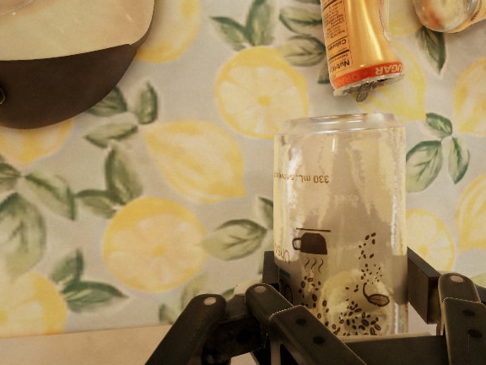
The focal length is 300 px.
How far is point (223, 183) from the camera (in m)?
0.240
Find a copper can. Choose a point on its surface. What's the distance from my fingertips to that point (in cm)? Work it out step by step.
Where the fingertips would meet: pixel (334, 260), depth ~ 16.6 cm
Copper can: pixel (362, 28), depth ~ 19.6 cm
Ahead = object depth - fingertip depth = 19.6 - 16.6 = 3.0 cm
Right of the fingertips ~ 2.4 cm
Down from the fingertips ~ -14.6 cm
Distance = sqrt(ahead**2 + right**2 + down**2) = sqrt(3.0**2 + 2.4**2 + (-14.6)**2) = 15.1 cm
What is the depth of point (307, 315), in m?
0.089
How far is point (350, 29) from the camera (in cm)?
19.8
